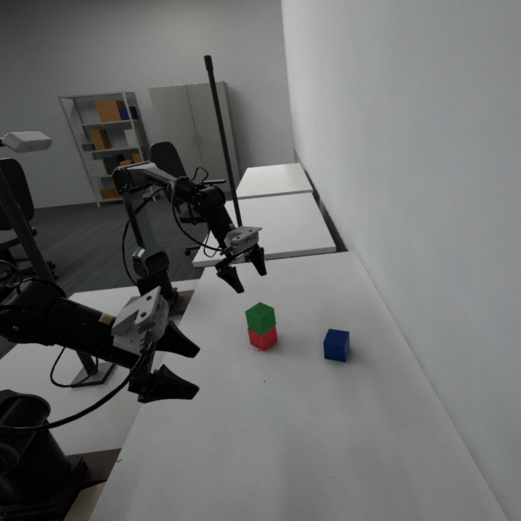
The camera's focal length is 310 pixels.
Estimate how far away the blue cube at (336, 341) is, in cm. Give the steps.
Real size ≈ 6.8 cm
Edge pixels: (334, 360), (338, 330)
Size in the image = sqrt((338 - 334)^2 + (360 - 330)^2) = 30 px
Distance from the camera = focal length * real size / size in the image = 310 * 6.8 / 30 = 70.3 cm
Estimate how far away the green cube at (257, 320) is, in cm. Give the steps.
Real size ≈ 7.8 cm
Edge pixels: (248, 326), (274, 310)
Size in the image = sqrt((274 - 248)^2 + (326 - 310)^2) = 31 px
Distance from the camera = focal length * real size / size in the image = 310 * 7.8 / 31 = 78.0 cm
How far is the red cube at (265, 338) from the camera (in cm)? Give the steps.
Real size ≈ 7.0 cm
Edge pixels: (249, 340), (277, 337)
Size in the image = sqrt((277 - 249)^2 + (340 - 337)^2) = 28 px
Distance from the camera = focal length * real size / size in the image = 310 * 7.0 / 28 = 77.5 cm
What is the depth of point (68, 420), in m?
0.302
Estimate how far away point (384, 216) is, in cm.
83.1
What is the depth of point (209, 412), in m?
0.629
